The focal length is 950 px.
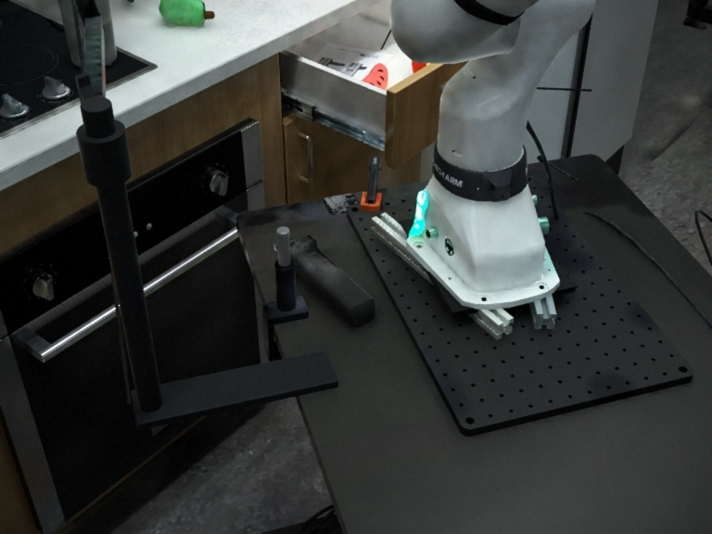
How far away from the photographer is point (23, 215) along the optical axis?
4.563ft

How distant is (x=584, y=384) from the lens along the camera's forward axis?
3.703 ft

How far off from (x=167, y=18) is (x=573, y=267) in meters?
0.832

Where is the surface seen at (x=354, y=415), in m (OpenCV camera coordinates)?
(-0.002, 0.173, 1.102)

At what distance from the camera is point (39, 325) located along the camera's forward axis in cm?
147.0

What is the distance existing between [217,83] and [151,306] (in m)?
0.401

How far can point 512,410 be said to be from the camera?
1.096 m

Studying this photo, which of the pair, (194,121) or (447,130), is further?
(194,121)

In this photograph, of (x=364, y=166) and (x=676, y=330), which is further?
(x=364, y=166)

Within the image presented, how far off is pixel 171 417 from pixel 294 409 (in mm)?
1071

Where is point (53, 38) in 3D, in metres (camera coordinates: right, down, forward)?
(-0.513, -0.388, 1.610)

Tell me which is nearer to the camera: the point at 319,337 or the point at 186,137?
the point at 319,337

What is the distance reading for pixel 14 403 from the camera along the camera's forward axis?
149.6 cm

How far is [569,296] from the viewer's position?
4.113ft

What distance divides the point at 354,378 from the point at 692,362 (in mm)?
420

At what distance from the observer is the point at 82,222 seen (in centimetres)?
145.2

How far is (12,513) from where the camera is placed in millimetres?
1639
